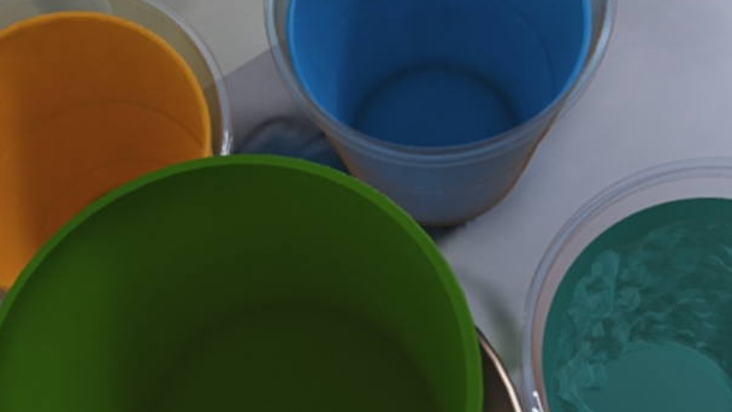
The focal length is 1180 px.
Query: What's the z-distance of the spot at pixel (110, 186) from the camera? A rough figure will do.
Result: I'd say 34 cm.
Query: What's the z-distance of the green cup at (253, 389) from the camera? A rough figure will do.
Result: I'd say 17 cm.
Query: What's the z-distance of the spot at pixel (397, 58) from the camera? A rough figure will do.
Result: I'd say 34 cm.
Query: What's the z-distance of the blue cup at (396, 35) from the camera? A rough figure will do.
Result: I'd say 33 cm.
